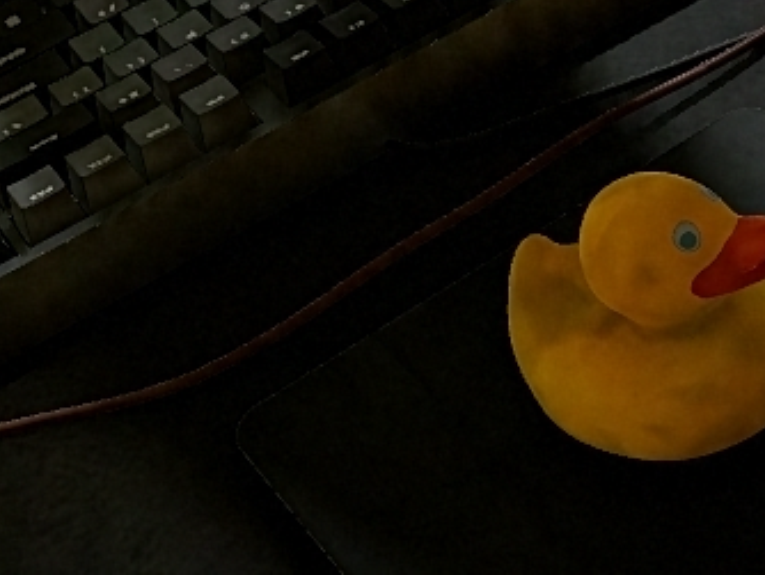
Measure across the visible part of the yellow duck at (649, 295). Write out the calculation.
True span ≈ 6.9 cm
Opposite edges: (627, 176), (679, 459)
Apparent span = √((679 - 627)² + (459 - 176)²) = 288 px
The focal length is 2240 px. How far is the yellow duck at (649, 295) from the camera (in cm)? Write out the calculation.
Depth = focal length · true span / apparent span = 2240 · 6.9 / 288 = 53.7 cm
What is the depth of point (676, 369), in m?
0.530
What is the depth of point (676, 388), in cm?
52.8
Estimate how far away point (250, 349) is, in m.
0.622
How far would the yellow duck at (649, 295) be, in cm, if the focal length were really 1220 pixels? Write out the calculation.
Depth = focal length · true span / apparent span = 1220 · 6.9 / 288 = 29.2 cm
